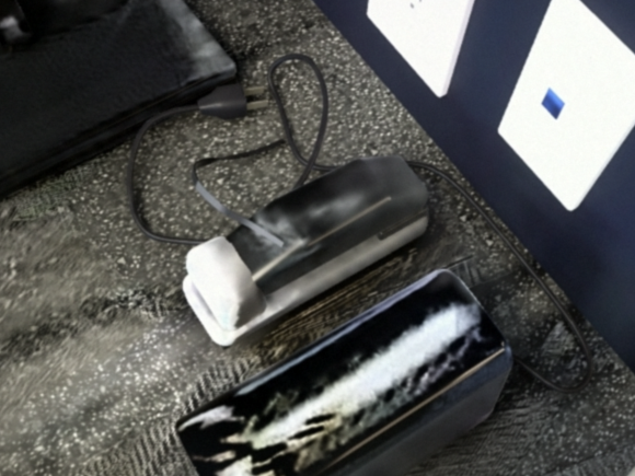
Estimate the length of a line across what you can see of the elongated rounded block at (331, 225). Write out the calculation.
Physical size ≈ 16.2 cm
Edge pixels: (192, 307), (417, 176)
Size in the image = √((417 − 192)² + (307 − 176)²) = 260 px
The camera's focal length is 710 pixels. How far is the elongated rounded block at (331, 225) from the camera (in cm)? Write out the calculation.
Distance from the camera = focal length × physical size / size in the image = 710 × 16.2 / 260 = 44.2 cm
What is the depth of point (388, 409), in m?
0.35
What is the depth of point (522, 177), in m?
0.46
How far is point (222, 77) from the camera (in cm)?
51.4
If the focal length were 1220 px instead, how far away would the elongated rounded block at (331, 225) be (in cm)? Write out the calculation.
Distance from the camera = focal length × physical size / size in the image = 1220 × 16.2 / 260 = 76.0 cm
